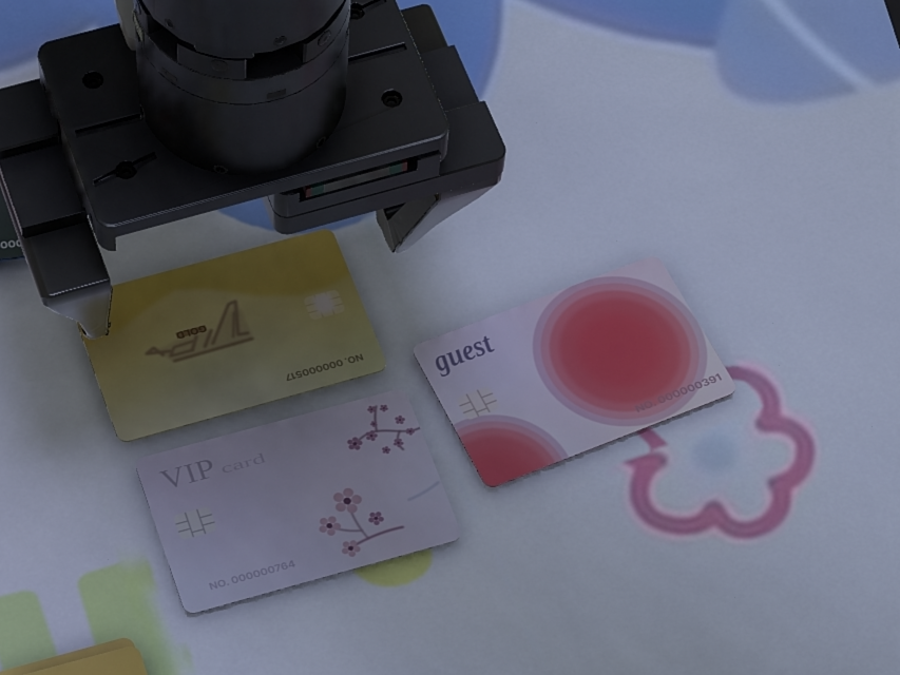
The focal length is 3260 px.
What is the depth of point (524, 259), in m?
1.020
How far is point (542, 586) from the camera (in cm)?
96.0
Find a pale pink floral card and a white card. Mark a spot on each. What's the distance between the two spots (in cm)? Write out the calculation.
Pale pink floral card: pixel (281, 502), depth ≈ 96.9 cm
White card: pixel (605, 389), depth ≈ 99.4 cm
Offset across the image ≈ 10.4 cm
Depth offset = 99.4 − 96.9 = 2.5 cm
Straight-line distance = √(offset across the image² + depth offset²) = √(10.4² + 2.5²) = 10.7 cm
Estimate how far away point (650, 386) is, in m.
0.995
